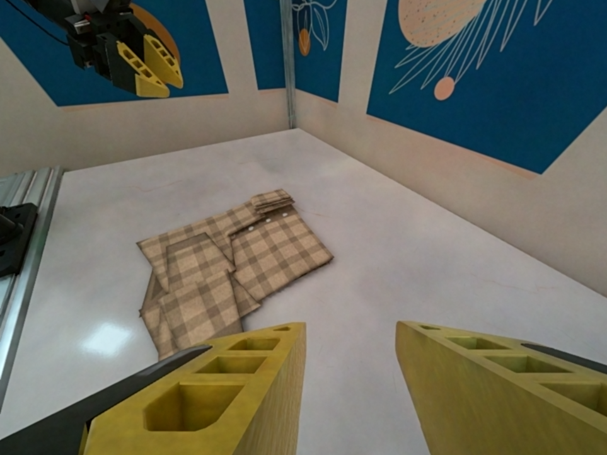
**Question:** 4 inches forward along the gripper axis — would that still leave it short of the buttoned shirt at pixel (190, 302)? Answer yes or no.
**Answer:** Yes

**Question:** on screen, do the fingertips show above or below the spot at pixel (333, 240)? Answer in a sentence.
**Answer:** The fingertips appear below the spot at pixel (333, 240) in the image.

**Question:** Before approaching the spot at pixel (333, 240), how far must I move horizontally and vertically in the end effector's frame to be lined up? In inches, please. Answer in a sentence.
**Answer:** The sideways and vertical offset from the gripper's axis to the spot at pixel (333, 240) is 0.4 inches to the right and 0.7 inches down.

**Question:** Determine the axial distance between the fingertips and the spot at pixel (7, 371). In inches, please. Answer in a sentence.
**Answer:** Along the tool axis, the spot at pixel (7, 371) sits beyond the tool tip by 5.0 inches.

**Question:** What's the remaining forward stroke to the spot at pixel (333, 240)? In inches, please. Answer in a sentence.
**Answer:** Along the gripper's pointing direction, the spot at pixel (333, 240) lies ahead of the fingertips by 11.8 inches.

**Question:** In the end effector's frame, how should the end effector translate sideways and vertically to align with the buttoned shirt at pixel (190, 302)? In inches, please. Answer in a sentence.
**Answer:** Aligning the claw with the buttoned shirt at pixel (190, 302) in the gripper's frame takes 7.6 inches to the left and 3.1 inches down.

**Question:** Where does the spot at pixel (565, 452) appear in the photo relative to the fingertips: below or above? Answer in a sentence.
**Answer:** The spot at pixel (565, 452) appears below the fingertips in the photo.

